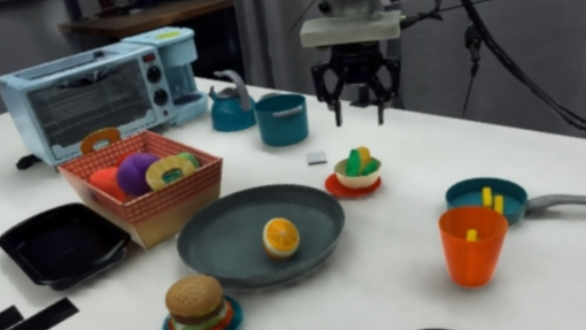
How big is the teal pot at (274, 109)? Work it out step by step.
True size ≈ 10.7 cm
Edges: (257, 123), (307, 113)
Apparent size = √((307 − 257)² + (123 − 113)²) = 51 px
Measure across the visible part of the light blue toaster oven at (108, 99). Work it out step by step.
True size ≈ 45.8 cm
Edges: (16, 128), (192, 74)
Apparent size = √((192 − 16)² + (128 − 74)²) = 184 px
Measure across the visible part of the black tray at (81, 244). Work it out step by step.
True size ≈ 14.8 cm
Edges: (20, 268), (108, 220)
Apparent size = √((108 − 20)² + (268 − 220)²) = 100 px
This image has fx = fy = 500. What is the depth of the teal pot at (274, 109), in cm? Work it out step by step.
Depth = focal length × true size ÷ apparent size = 500 × 10.7 ÷ 51 = 104.9 cm
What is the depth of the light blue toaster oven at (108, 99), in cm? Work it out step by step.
Depth = focal length × true size ÷ apparent size = 500 × 45.8 ÷ 184 = 124.5 cm
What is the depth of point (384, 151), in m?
0.983
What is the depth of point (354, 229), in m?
0.763
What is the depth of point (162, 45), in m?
1.178
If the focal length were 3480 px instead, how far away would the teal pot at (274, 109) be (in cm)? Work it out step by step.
Depth = focal length × true size ÷ apparent size = 3480 × 10.7 ÷ 51 = 730.1 cm
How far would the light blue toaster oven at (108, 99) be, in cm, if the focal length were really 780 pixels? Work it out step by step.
Depth = focal length × true size ÷ apparent size = 780 × 45.8 ÷ 184 = 194.2 cm
